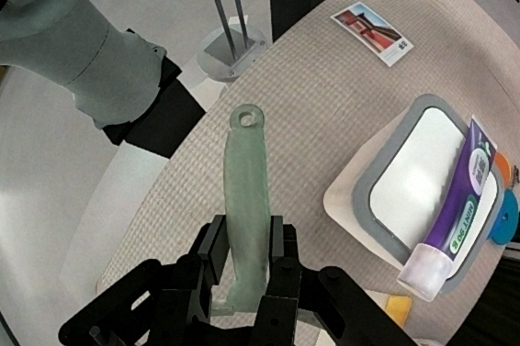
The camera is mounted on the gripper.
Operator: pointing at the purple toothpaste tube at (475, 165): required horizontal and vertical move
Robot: 6.9 in to the right, 1.4 in up
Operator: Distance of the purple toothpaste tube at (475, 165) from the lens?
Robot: 5.5 in
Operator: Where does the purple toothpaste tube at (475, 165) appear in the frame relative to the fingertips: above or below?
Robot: above
